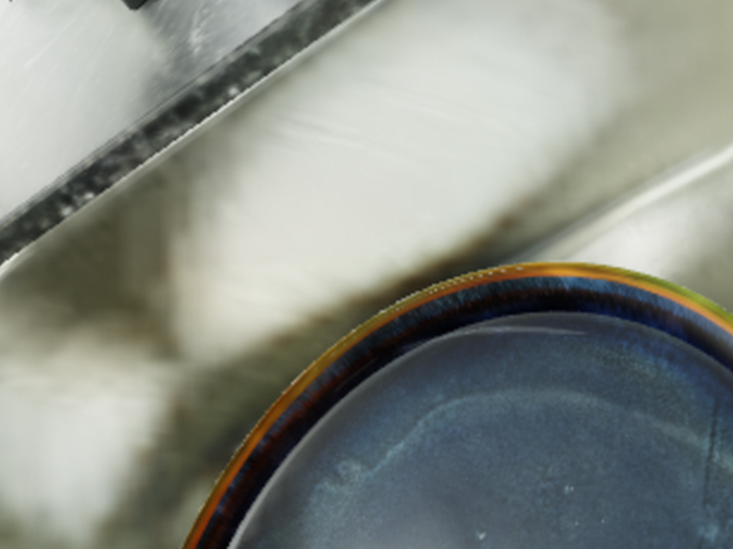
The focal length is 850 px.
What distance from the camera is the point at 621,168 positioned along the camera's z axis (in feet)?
0.935

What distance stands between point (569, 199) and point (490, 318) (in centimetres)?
5.1

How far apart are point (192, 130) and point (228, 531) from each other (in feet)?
0.468

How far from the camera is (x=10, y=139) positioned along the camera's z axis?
34.3 centimetres

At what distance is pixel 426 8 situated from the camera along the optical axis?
0.244 metres

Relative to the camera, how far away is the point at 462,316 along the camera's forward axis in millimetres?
306

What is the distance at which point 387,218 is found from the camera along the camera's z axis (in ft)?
0.980

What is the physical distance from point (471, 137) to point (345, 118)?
0.043m

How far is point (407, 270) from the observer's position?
1.034 ft

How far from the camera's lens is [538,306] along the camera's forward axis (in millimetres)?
289

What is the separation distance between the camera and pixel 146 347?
0.318 meters

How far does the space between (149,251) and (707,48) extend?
7.71 inches

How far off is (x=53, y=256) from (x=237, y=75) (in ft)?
0.307

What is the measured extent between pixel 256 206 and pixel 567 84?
110 mm

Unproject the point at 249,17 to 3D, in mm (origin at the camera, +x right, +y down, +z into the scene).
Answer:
(-36, -80, 259)

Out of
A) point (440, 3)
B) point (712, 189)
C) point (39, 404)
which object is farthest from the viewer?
point (39, 404)

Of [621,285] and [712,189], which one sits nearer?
[621,285]

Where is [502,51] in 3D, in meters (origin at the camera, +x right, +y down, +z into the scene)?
(0.042, -0.070, 0.256)

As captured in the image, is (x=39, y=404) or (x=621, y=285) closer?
(x=621, y=285)

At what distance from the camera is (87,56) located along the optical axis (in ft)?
1.175

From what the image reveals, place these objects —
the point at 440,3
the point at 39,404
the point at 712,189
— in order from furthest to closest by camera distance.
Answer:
the point at 39,404 → the point at 712,189 → the point at 440,3

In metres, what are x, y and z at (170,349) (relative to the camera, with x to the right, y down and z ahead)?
(-0.072, 0.027, 0.321)

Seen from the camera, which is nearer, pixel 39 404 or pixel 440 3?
pixel 440 3
